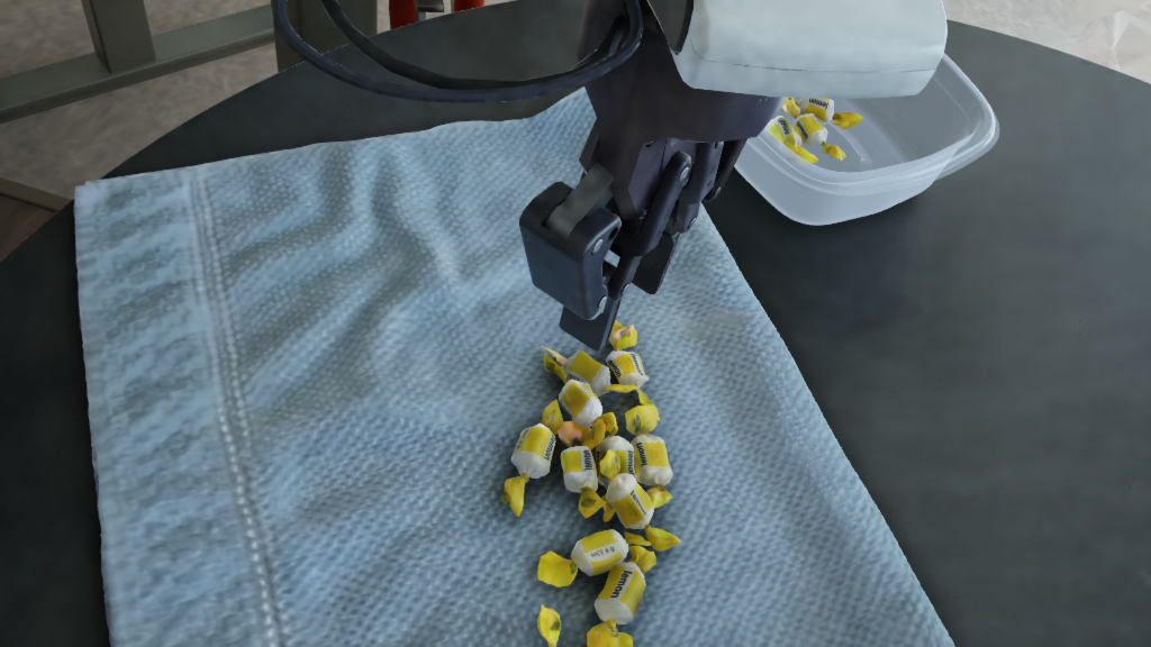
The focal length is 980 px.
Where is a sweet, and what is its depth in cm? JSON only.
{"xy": [646, 474], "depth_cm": 44.8}
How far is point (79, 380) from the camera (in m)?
0.454
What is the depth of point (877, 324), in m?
0.551
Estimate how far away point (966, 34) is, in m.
0.749
